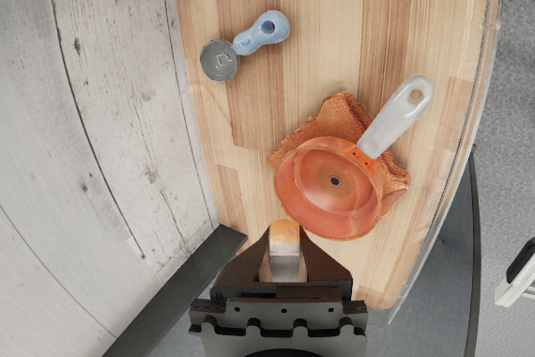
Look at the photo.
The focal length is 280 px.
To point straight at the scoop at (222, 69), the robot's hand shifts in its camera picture up.
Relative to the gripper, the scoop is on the left.
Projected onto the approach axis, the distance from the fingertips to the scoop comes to 1.9 inches.
